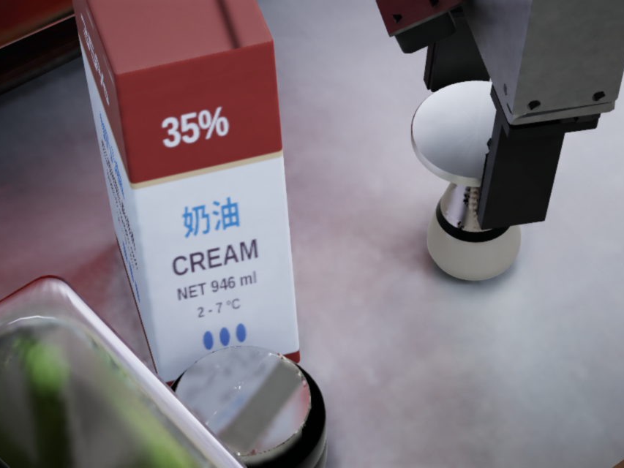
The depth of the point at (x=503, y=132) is 1.03 meters.
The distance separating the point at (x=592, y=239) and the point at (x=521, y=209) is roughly 0.10 meters.
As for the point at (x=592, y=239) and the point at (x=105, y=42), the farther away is the point at (x=592, y=239).
